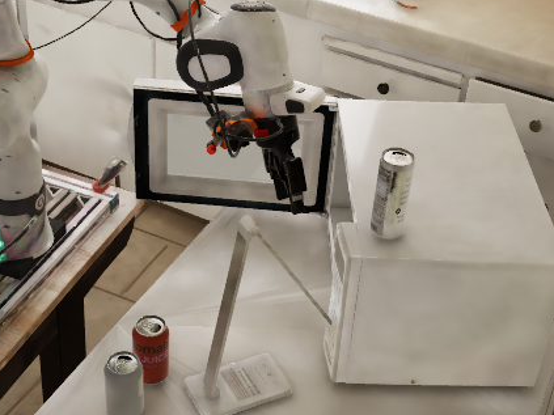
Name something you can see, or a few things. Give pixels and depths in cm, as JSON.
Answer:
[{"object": "red can", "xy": [153, 327], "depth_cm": 181.6}, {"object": "white desk lamp", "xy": [215, 384], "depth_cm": 180.4}, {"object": "gray can", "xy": [118, 380], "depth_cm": 172.5}, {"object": "silver can", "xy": [402, 168], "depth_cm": 166.5}]

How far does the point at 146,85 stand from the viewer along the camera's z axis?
2122 mm

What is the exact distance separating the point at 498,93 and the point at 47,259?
4.045 ft

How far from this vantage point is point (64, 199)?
222.5cm

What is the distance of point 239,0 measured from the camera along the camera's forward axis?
287.8 centimetres

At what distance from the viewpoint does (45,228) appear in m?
2.038

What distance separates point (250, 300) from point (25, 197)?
0.487 metres

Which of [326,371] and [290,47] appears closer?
[326,371]

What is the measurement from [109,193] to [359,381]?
28.69 inches

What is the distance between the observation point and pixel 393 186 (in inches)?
66.29

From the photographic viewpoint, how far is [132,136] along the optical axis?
2231mm

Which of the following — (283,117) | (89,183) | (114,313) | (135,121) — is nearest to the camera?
(283,117)

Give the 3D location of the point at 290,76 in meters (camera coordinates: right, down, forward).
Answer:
(0.021, -0.210, 1.651)

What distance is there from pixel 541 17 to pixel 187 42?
1.413m

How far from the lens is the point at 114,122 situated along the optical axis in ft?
10.920

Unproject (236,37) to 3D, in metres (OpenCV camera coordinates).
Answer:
(-0.063, -0.266, 1.610)

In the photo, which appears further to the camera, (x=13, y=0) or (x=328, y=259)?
(x=13, y=0)

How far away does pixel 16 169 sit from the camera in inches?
75.00
